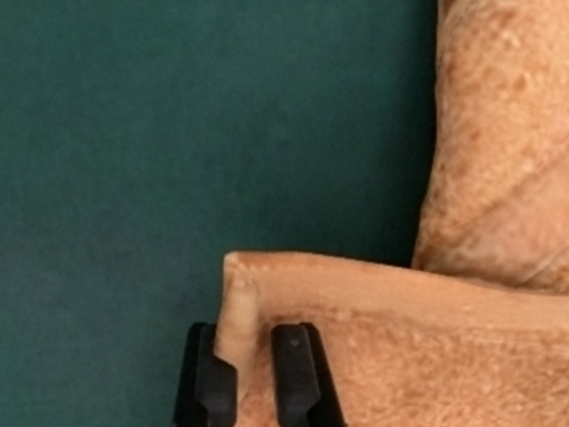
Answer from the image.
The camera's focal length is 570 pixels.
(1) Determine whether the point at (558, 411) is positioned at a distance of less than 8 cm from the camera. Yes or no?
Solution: No.
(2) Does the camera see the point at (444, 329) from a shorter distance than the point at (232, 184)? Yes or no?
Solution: Yes.
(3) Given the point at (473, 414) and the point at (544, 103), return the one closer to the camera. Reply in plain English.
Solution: It's the point at (544, 103).
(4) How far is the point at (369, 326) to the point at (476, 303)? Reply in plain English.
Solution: I get 2.9 cm.
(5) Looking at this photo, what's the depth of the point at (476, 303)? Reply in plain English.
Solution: Depth: 15.9 cm.
